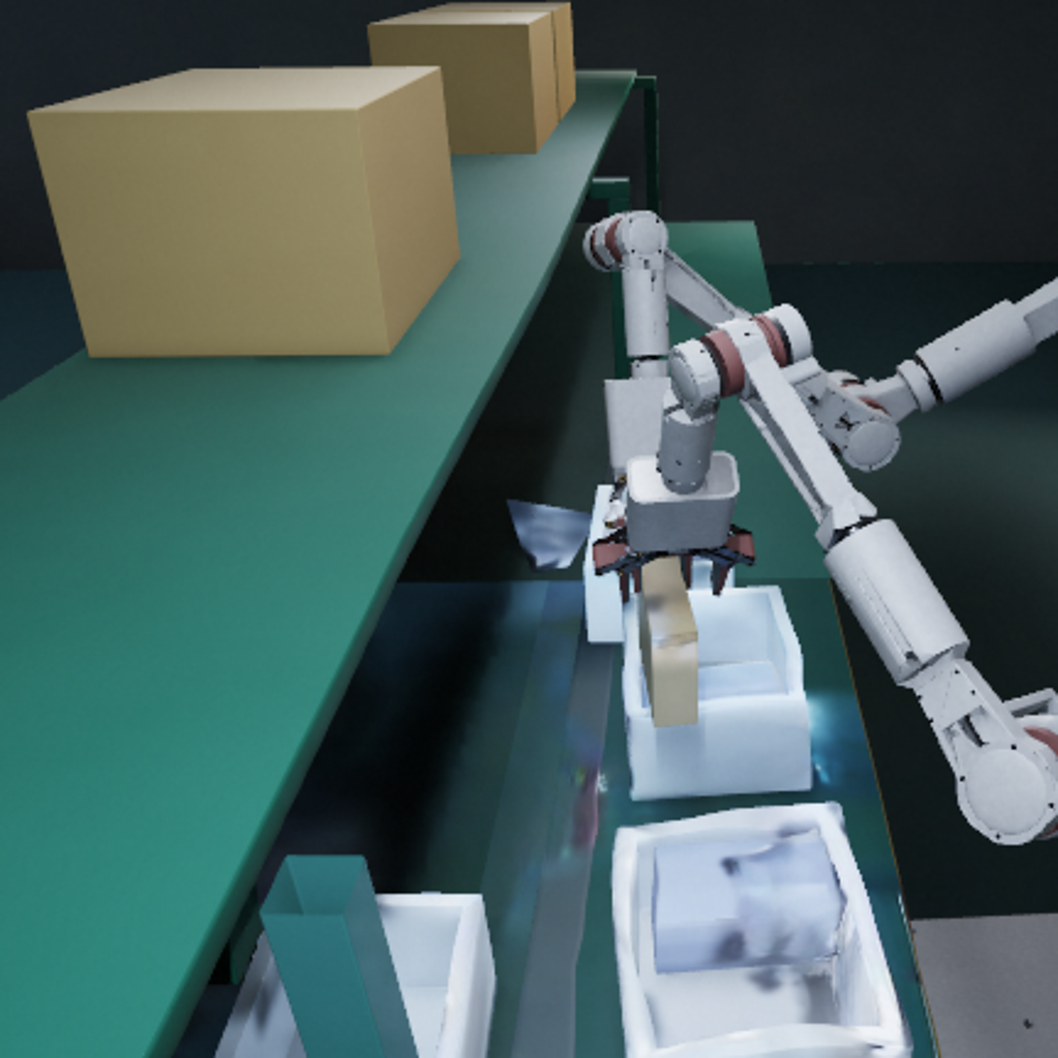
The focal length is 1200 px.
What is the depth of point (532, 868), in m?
1.19
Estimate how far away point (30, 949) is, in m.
0.48
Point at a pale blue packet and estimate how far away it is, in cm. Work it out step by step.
Position in the image: (699, 907)
Opposite edges: (651, 910), (842, 896)
Size in the image = √((842 - 651)² + (910 - 896)²) = 192 px
Actual size ≈ 16.0 cm
Distance from the camera = focal length · actual size / size in the image = 1200 · 16.0 / 192 = 100.0 cm
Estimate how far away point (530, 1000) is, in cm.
104.1
